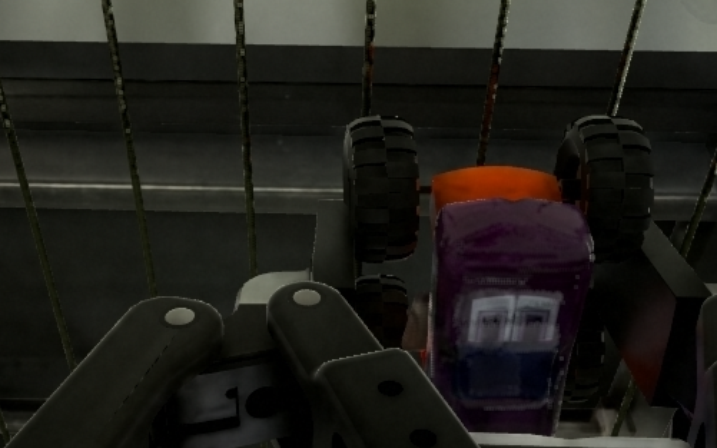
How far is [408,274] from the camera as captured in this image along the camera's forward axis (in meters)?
0.272

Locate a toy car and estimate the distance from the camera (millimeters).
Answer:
(480, 322), 136 millimeters

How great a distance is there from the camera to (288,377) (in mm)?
118

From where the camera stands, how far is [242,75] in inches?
6.17

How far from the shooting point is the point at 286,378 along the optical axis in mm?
118

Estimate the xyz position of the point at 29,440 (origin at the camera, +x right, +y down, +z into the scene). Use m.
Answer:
(-0.037, 0.024, 0.091)

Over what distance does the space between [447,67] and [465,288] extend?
97 mm

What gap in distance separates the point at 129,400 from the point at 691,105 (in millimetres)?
181

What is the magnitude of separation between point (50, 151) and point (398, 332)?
119 mm

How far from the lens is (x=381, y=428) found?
0.292 feet

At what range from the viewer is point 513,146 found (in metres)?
0.236

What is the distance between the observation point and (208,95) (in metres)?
0.221

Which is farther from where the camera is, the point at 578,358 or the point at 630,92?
the point at 630,92

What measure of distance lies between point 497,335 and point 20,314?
0.202 m

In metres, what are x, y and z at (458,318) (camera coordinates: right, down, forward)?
(0.016, 0.015, 0.136)

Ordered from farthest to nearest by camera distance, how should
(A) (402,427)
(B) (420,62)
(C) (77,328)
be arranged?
(C) (77,328)
(B) (420,62)
(A) (402,427)

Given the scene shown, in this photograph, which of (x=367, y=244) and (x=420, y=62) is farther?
(x=420, y=62)

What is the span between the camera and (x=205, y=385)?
11.3cm
